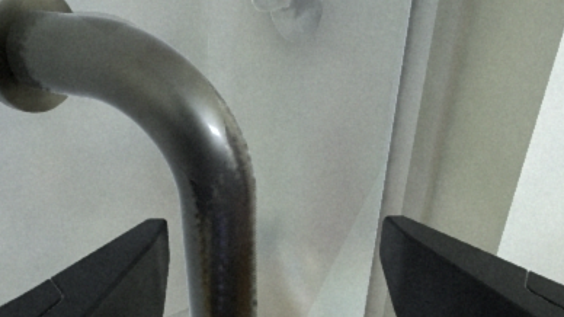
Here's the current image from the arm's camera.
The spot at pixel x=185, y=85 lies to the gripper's left.
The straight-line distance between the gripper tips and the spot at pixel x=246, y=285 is 2.2 cm.
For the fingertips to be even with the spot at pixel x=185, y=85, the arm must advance 0.9 cm.
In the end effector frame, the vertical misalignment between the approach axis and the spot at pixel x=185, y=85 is 3.2 cm up.
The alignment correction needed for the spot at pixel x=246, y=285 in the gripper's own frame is 0.6 cm left and 1.8 cm down.
